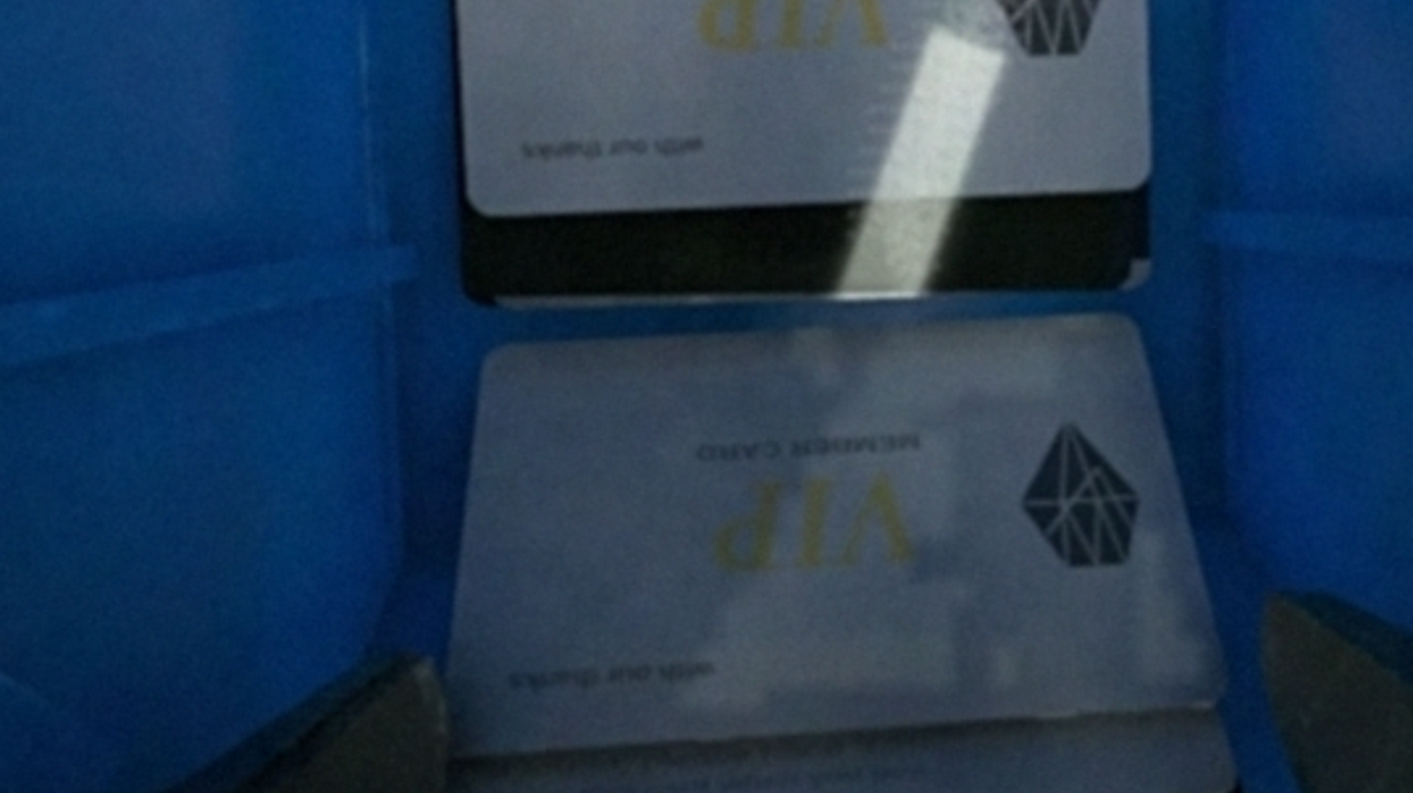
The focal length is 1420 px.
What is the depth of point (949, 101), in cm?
17.9
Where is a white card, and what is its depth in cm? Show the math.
Pixel: (826, 568)
Edges: (459, 553), (1184, 503)
Size in the image = √((1184 - 459)² + (553 - 503)²) = 727 px
True size ≈ 8.6 cm
Distance from the camera = focal length · true size / size in the image = 1420 · 8.6 / 727 = 16.8 cm
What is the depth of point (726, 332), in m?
0.188
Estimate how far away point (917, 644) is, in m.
0.159
